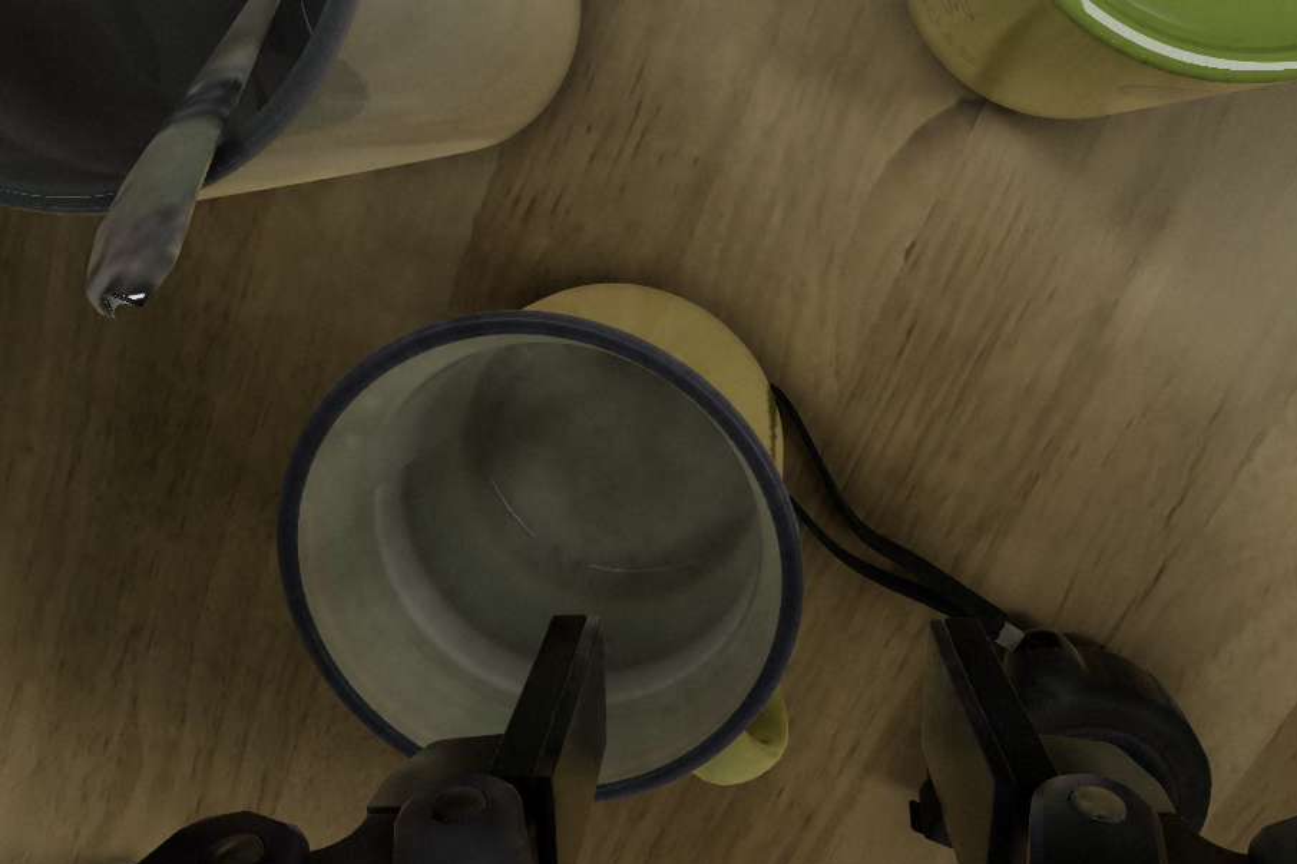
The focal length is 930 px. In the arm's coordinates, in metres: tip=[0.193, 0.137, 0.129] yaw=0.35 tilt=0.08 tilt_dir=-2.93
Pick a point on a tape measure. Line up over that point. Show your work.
Tape measure: pixel (1071, 708)
Going straight down, the gripper lands at: (772, 569)
Gap right in the picture ≈ 0.071 m
Gap up in the picture ≈ -0.056 m
Picture right, in the arm's axes = (cos(yaw), sin(yaw)) = (cos(0.35), sin(0.35)) = (0.939, 0.343)
Picture up, in the arm's axes = (-sin(yaw), cos(yaw)) = (-0.343, 0.939)
Move = gap right × picture right + gap up × picture up = 0.071 × (0.939, 0.343) + (-0.056) × (-0.343, 0.939) = (0.086, -0.028) m
Target = tip + move = (0.193, 0.137) + (0.086, -0.028) = (0.279, 0.109) m
Length of the move = √(0.086² + (-0.028)²) = 0.090 m
Already lined up (within 0.02 m)? 0.090 ≥ 0.02, so no
